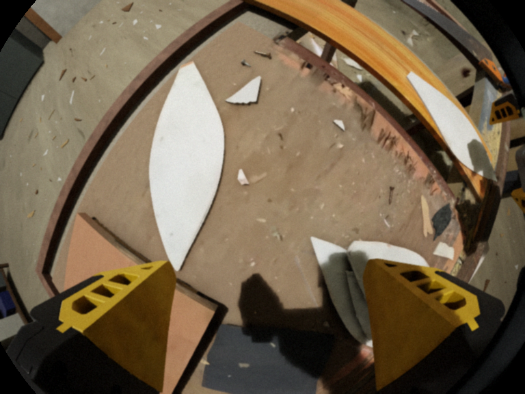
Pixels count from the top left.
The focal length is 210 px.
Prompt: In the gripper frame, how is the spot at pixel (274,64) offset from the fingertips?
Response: right 0.007 meters, up 0.122 meters, forward 0.192 meters

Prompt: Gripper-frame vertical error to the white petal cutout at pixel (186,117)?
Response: up 0.060 meters

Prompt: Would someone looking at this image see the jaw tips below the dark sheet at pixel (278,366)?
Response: no

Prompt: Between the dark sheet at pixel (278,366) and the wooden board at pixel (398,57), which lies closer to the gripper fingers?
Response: the dark sheet

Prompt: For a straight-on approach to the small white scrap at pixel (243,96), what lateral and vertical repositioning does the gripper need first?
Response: left 0.028 meters, up 0.080 meters

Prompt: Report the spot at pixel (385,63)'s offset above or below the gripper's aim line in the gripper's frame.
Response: up 0.142 meters

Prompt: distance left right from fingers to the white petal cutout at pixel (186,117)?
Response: left 0.090 meters

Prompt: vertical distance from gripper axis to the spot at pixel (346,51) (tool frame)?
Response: up 0.150 meters

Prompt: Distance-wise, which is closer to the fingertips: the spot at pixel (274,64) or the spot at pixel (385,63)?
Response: the spot at pixel (274,64)

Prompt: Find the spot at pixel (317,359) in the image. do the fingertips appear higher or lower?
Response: higher

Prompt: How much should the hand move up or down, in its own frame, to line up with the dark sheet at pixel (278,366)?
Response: down 0.190 meters

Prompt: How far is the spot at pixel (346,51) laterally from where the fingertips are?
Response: right 0.098 meters

